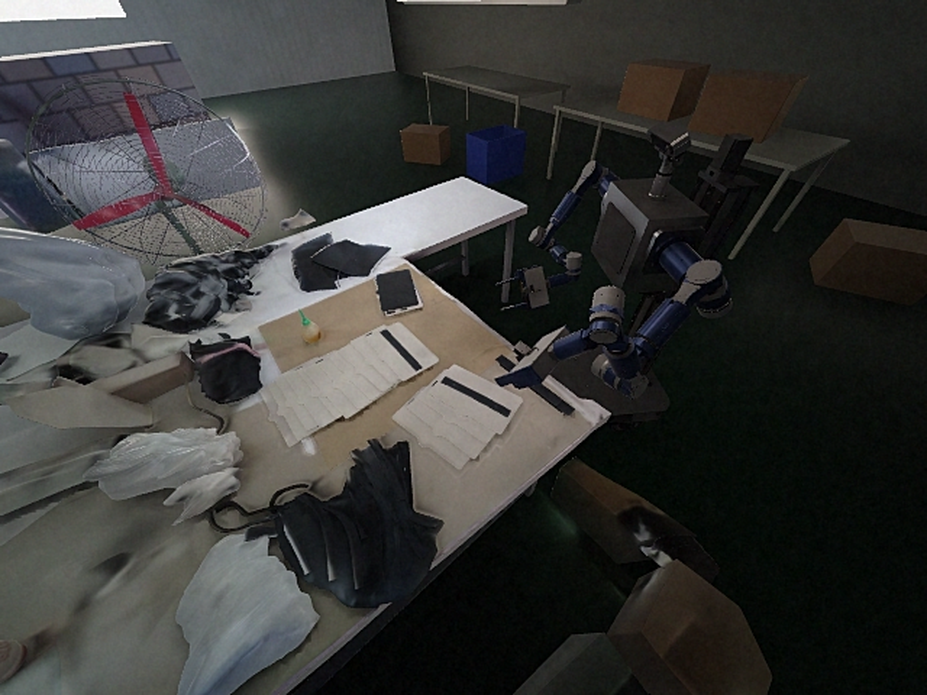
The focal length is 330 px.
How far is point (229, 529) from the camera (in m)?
0.827
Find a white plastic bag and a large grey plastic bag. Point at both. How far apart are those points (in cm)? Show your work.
White plastic bag: at (232, 630), depth ≈ 65.2 cm
Large grey plastic bag: at (90, 287), depth ≈ 124.3 cm
Difference in the image plane ≈ 124.0 cm
Depth difference = 124.3 - 65.2 = 59.1 cm
Total distance = √(difference in the image plane² + depth difference²) = √(124.0² + 59.1²) = 137.4 cm
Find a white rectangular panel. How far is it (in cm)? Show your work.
Pixel: (478, 396)
Edges: (438, 380), (512, 417)
Apparent span = √((512 - 438)² + (417 - 380)²) = 83 px
True span ≈ 27.7 cm
Distance = focal length × true span / apparent span = 330 × 27.7 / 83 = 110.1 cm
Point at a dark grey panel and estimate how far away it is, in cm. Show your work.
Pixel: (399, 288)
Edges: (376, 294), (414, 286)
Apparent span = √((414 - 376)² + (294 - 286)²) = 39 px
True span ≈ 16.8 cm
Distance = focal length × true span / apparent span = 330 × 16.8 / 39 = 142.2 cm
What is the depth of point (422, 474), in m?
0.923
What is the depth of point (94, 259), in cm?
129.2
